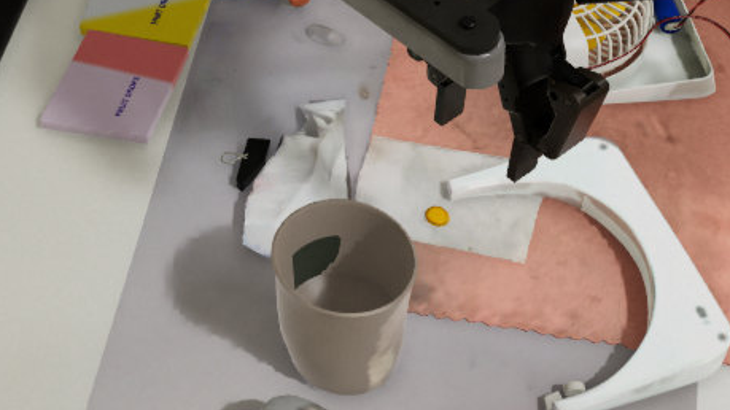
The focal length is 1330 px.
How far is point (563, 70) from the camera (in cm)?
76.0
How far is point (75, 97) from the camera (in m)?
1.096
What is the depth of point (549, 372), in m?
0.910
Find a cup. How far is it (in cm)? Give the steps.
Pixel: (350, 280)
Opposite edges: (319, 387), (355, 200)
Span in the image = √((355 − 319)² + (387 − 200)²) = 190 px
True span ≈ 13.2 cm
Distance from the camera = focal length × true span ÷ span in the image = 1330 × 13.2 ÷ 190 = 92.4 cm
